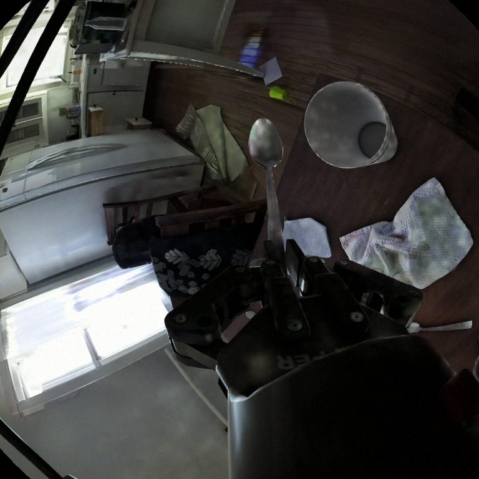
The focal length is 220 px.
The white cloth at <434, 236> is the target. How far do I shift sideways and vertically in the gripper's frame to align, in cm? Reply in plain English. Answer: The gripper should go 28.9 centimeters right and 1.8 centimeters down.
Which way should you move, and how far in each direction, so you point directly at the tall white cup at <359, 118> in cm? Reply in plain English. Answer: 15.4 centimeters right and 14.6 centimeters up, roughly.
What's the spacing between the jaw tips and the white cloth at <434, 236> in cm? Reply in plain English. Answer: 29.9 centimeters.
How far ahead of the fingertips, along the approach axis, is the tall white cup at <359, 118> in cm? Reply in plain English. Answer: 14.7 centimeters more.
